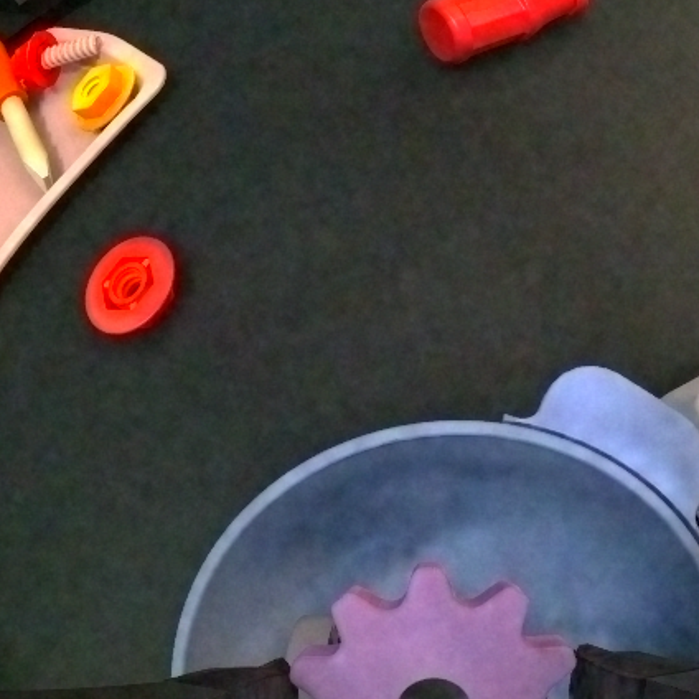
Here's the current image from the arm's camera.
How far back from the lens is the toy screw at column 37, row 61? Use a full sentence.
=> The picture puts the toy screw at column 37, row 61 at a depth of 8.9 inches.
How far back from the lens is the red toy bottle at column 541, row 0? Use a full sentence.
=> The picture puts the red toy bottle at column 541, row 0 at a depth of 7.2 inches.
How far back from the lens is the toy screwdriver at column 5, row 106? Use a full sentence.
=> The picture puts the toy screwdriver at column 5, row 106 at a depth of 8.7 inches.
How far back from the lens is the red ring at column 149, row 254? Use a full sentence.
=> The picture puts the red ring at column 149, row 254 at a depth of 7.0 inches.
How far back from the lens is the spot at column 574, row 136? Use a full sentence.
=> The picture puts the spot at column 574, row 136 at a depth of 7.3 inches.
